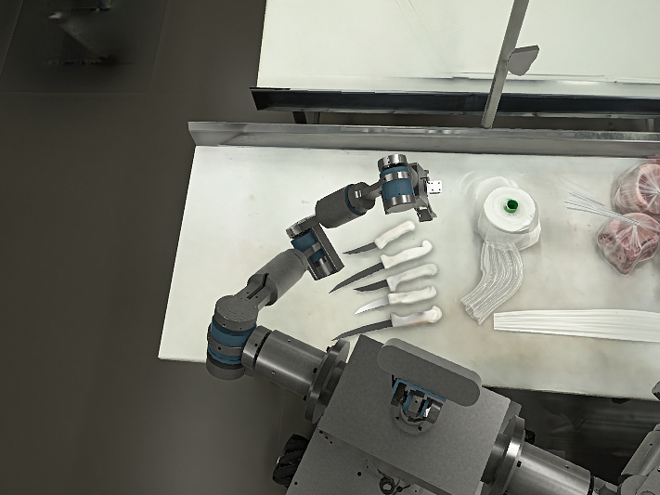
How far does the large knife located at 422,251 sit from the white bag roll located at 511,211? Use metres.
roughly 0.24 m
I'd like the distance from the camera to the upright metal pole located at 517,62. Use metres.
roughly 1.51 m
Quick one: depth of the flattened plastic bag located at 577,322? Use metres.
roughly 1.67 m
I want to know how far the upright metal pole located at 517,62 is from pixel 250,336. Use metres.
roughly 0.86 m
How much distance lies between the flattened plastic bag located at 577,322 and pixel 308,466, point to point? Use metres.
roughly 0.94 m
